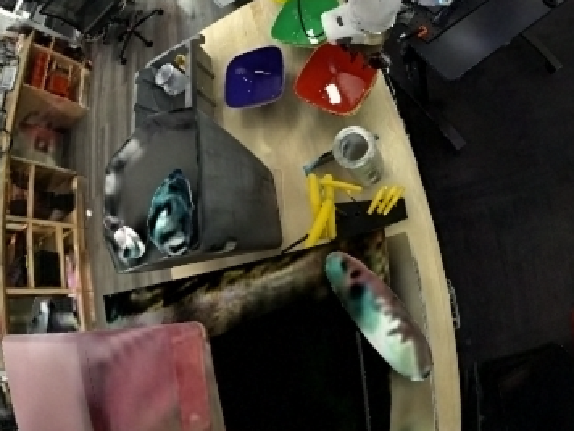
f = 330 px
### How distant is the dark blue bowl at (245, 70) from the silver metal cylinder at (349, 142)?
approximately 48.1 centimeters

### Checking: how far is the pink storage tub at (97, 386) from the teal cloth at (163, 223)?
approximately 33.5 centimeters

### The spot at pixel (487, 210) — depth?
approximately 142.8 centimeters

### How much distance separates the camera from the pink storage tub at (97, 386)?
approximately 34.4 centimeters

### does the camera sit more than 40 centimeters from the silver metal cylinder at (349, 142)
yes

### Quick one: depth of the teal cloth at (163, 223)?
approximately 60.2 centimeters

